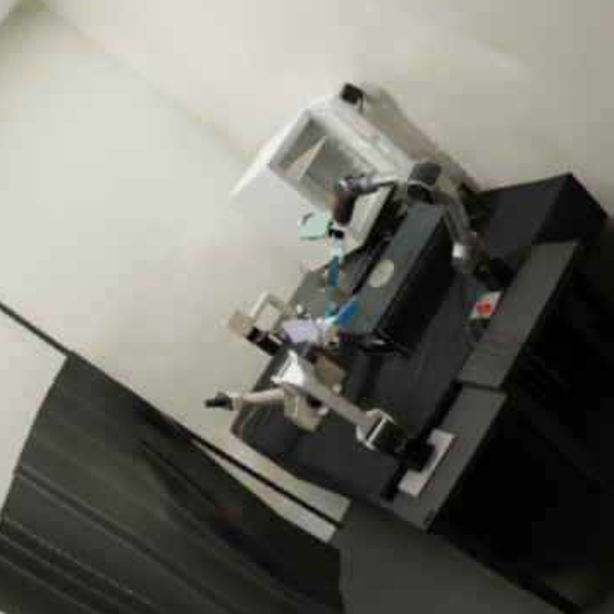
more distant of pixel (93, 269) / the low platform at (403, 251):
Pixel (93, 269).
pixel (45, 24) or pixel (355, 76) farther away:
Pixel (45, 24).
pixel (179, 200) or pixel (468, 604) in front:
Pixel (468, 604).
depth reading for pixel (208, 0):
2.0 m.
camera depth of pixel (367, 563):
2.6 m.
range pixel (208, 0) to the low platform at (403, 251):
1.1 m.
